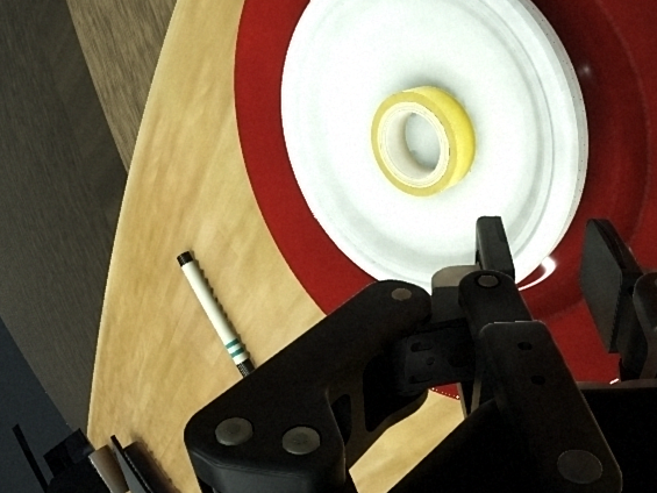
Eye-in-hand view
With the surface at column 375, row 199 as zero, what's the depth of the surface at column 142, row 230?
A. 15 centimeters
B. 6 centimeters
C. 9 centimeters
D. 25 centimeters
D

What's the extra depth of the surface at column 377, row 323 beyond the surface at column 205, row 436? No need to be exact.
3 centimeters.

How far from the camera would you say the surface at column 179, row 492 is?
A. 80 centimeters
B. 204 centimeters
C. 127 centimeters
D. 325 centimeters
A

Quick check: how far is the surface at column 440, row 84 from the surface at column 205, row 436?
A. 37 centimeters
B. 71 centimeters
C. 135 centimeters
D. 19 centimeters
D

i need the depth for the surface at column 128, row 277
A. 14 centimeters
B. 60 centimeters
C. 37 centimeters
D. 23 centimeters
B

The surface at column 440, row 84 is how far from the camera?
A. 24 centimeters
B. 52 centimeters
A

need distance the surface at column 377, row 323 to the surface at column 128, row 277
A. 54 centimeters
B. 33 centimeters
A

Kindly provide the distance between the surface at column 179, row 492 and the surface at column 142, row 230.
A. 45 centimeters
B. 98 centimeters
C. 211 centimeters
D. 457 centimeters
A

